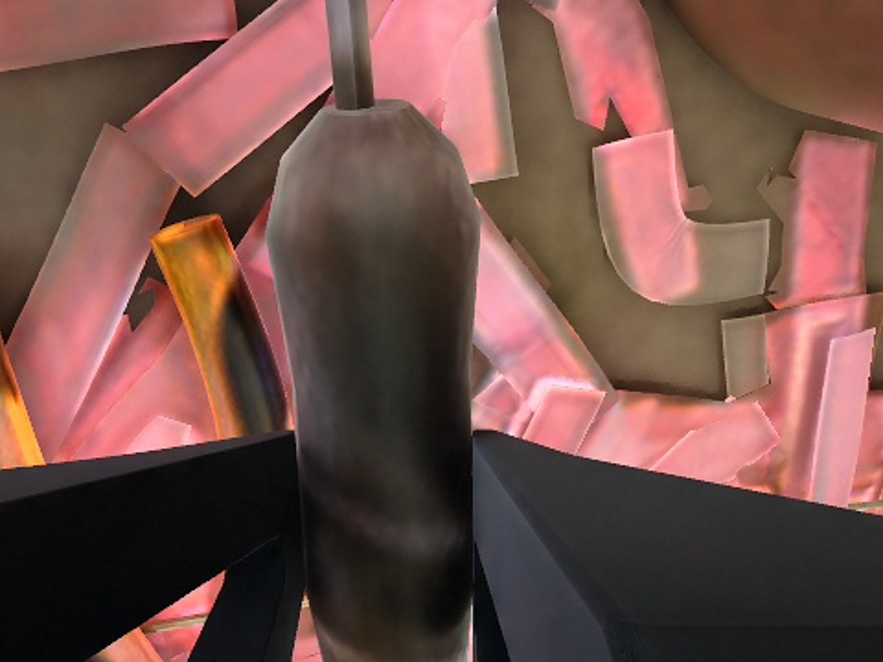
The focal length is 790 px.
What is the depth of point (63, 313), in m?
0.146
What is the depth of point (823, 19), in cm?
10.5
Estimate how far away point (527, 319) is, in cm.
15.9
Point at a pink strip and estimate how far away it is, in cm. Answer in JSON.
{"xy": [826, 274], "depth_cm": 17.9}
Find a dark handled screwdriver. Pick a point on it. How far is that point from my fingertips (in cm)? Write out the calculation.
Where the fingertips would meet: at (392, 481), depth ≈ 9.4 cm
Dark handled screwdriver: at (401, 559), depth ≈ 7.9 cm
Forward = object depth - fingertip depth = 7.9 - 9.4 = -1.5 cm
Right of the fingertips ≈ 0.2 cm
Down from the fingertips ≈ 0.5 cm
Distance = sqrt(forward^2 + right^2 + down^2) = sqrt((-1.5)^2 + 0.2^2 + 0.5^2) = 1.6 cm
